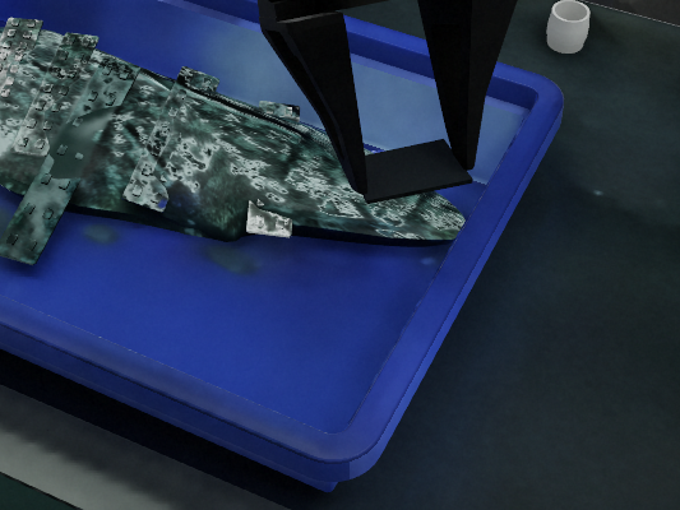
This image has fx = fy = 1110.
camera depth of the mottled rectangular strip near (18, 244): 53.6 centimetres.
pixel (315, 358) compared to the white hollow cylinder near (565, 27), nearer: Pixel (315, 358).
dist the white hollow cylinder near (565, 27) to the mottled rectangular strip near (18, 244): 33.2 centimetres.
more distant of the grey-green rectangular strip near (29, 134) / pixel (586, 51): Pixel (586, 51).
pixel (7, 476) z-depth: 46.7 centimetres.
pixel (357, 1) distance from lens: 39.9 centimetres.
